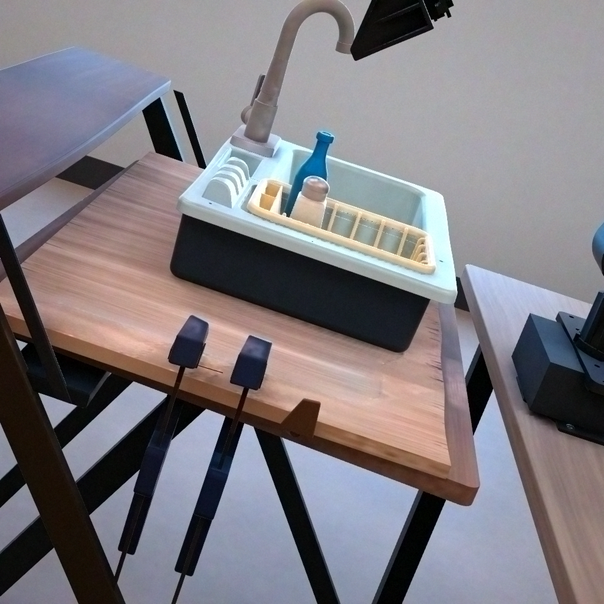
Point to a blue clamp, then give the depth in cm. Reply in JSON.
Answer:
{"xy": [197, 332], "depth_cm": 80.3}

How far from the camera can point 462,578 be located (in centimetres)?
206.5

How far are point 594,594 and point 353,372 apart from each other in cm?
27.6

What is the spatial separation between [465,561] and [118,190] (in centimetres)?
123.0

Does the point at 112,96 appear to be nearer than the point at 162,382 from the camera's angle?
No

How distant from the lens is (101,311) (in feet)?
2.918

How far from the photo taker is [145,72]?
139.6 cm

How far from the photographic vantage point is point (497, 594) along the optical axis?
2055 mm

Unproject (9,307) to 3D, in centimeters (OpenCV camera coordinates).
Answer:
(-22.6, 0.4, 84.0)

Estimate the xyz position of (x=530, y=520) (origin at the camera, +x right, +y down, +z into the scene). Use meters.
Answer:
(0.500, 0.478, 2.381)

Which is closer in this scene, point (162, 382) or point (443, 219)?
point (162, 382)

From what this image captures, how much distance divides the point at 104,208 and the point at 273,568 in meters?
0.956

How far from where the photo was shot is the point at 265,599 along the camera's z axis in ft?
5.923

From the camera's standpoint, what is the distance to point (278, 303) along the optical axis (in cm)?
100.7

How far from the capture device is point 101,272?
96.8 cm

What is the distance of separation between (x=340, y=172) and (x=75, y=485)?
597 mm

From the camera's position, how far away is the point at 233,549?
75.20 inches

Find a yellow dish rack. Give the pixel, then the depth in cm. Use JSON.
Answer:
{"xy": [265, 190], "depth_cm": 108.9}

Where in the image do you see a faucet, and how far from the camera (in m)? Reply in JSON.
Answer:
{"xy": [266, 97], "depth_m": 1.213}

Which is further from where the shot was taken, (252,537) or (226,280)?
(252,537)
